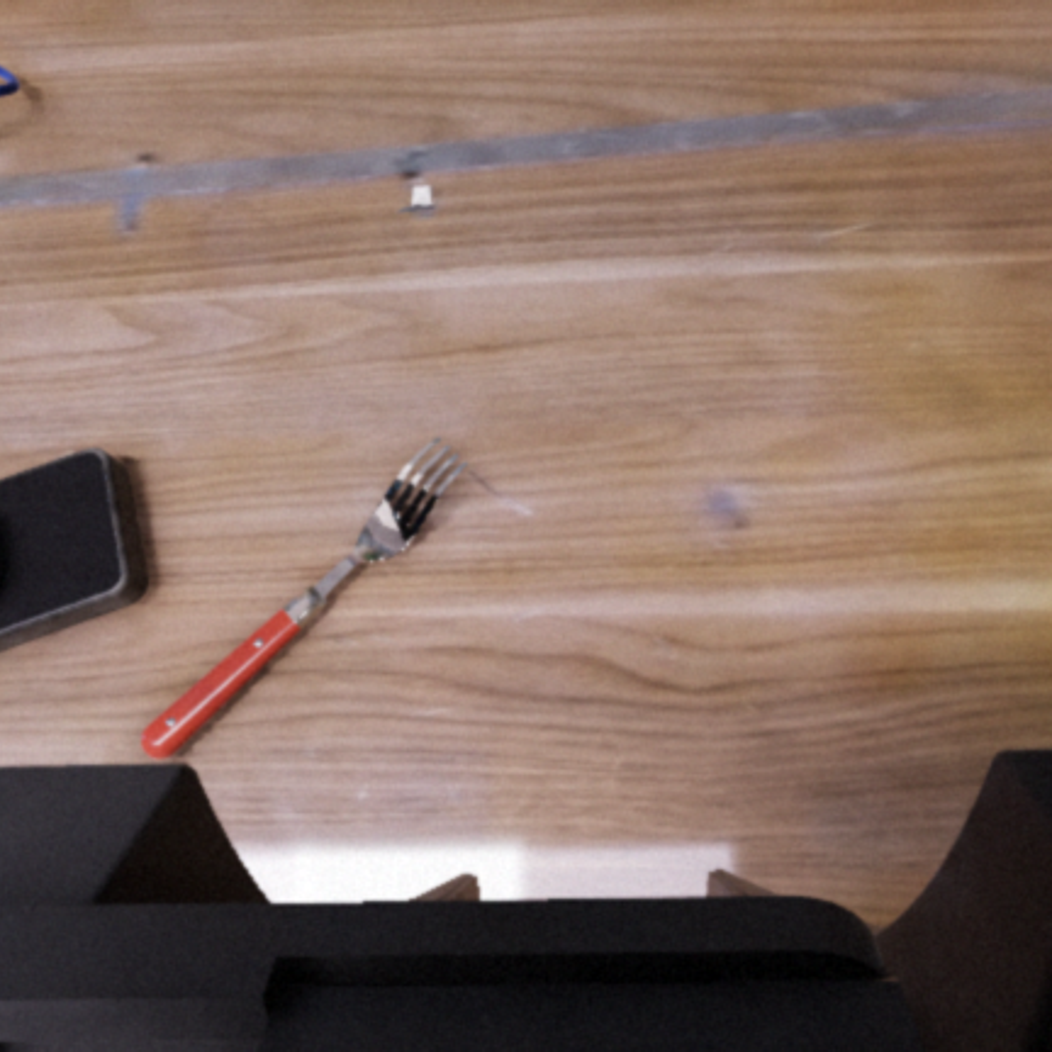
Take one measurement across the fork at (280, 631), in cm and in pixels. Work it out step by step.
Physical span ≈ 18.9 cm
Edges: (154, 759), (457, 453)
Span in pixels = √((457 − 154)² + (759 − 453)²) = 431 px
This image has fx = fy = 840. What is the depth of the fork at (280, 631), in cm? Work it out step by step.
Distance = focal length × physical span / span in pixels = 840 × 18.9 / 431 = 36.8 cm
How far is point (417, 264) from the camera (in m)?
0.445
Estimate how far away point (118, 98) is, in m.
0.501
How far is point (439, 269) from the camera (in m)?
0.443
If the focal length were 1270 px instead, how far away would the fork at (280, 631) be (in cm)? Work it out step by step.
Distance = focal length × physical span / span in pixels = 1270 × 18.9 / 431 = 55.7 cm
